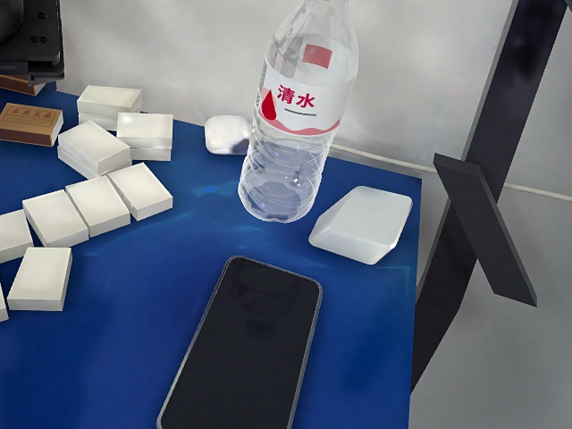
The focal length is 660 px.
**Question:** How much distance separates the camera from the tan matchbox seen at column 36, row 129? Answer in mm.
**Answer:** 580

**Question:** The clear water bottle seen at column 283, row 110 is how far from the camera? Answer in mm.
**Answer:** 472

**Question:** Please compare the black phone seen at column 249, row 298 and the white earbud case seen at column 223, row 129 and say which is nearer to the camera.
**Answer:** black phone

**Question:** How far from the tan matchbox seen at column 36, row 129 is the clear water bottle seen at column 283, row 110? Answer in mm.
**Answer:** 245

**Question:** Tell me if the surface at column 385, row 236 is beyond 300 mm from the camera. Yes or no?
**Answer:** yes

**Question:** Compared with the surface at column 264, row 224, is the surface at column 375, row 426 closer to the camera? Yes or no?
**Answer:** yes

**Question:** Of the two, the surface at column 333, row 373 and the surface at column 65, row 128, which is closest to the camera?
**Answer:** surface at column 333, row 373

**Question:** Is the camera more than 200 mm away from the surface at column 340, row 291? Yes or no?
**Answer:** yes

